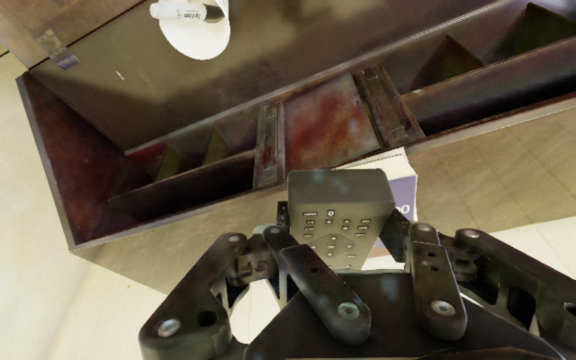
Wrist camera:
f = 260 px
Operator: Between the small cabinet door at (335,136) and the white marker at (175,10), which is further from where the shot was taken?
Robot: The small cabinet door is the farther one.
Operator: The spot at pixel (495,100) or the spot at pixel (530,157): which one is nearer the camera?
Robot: The spot at pixel (530,157).
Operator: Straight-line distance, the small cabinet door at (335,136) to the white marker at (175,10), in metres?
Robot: It's about 0.271 m.
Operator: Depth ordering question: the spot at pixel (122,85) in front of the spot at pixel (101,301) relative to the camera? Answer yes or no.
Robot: Yes
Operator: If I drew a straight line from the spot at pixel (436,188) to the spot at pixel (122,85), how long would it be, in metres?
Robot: Somewhere around 0.587 m.
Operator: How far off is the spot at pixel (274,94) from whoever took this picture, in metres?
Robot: I'd estimate 0.530 m.
